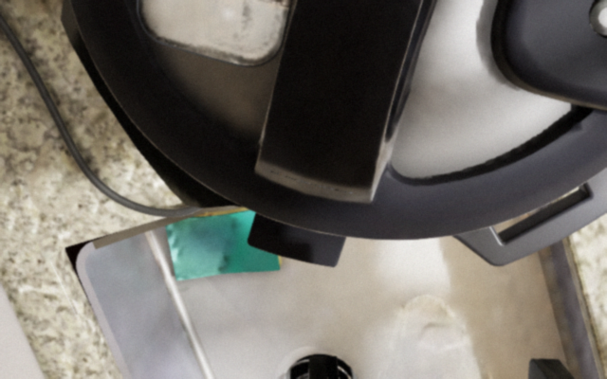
| depth at the black power cord seen at (82, 164) | 46 cm |
| depth at the surface at (502, 217) | 22 cm |
| depth at the surface at (541, 48) | 18 cm |
| depth at the surface at (506, 339) | 63 cm |
| depth at the surface at (484, 338) | 63 cm |
| depth at the surface at (583, 105) | 20 cm |
| the surface at (413, 327) depth estimate | 64 cm |
